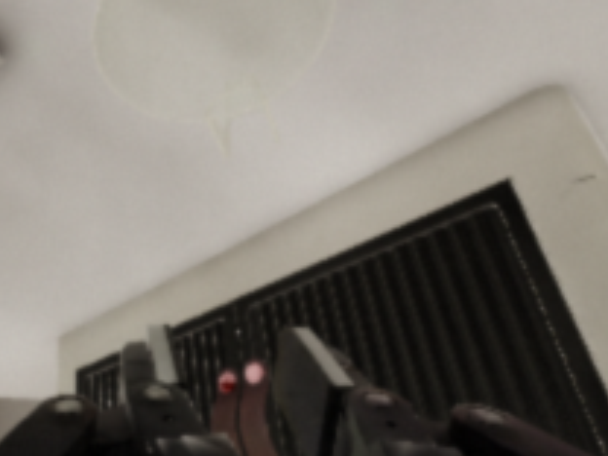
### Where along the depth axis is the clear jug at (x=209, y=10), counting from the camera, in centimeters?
around 27.3 centimeters

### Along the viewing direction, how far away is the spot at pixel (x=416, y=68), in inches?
around 14.8 inches

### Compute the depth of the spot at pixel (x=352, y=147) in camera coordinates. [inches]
around 16.5 inches

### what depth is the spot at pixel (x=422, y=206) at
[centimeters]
around 41.8 centimeters

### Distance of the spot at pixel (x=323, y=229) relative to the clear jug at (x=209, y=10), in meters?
around 0.208 meters

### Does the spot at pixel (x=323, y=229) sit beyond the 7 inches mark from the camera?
yes

